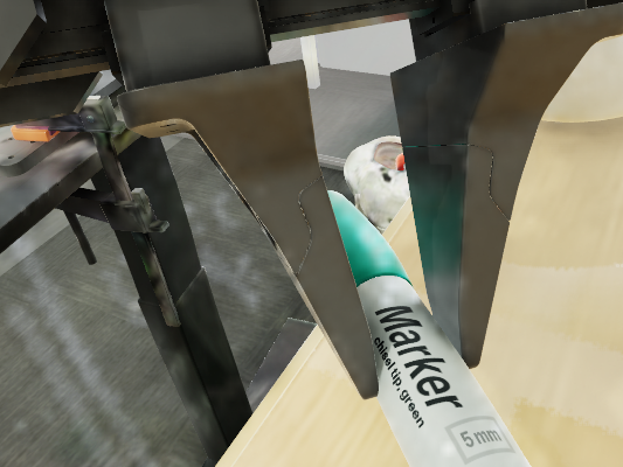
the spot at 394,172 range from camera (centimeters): 145.1
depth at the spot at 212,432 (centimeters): 96.7
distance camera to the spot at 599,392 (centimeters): 19.2
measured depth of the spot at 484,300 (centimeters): 12.6
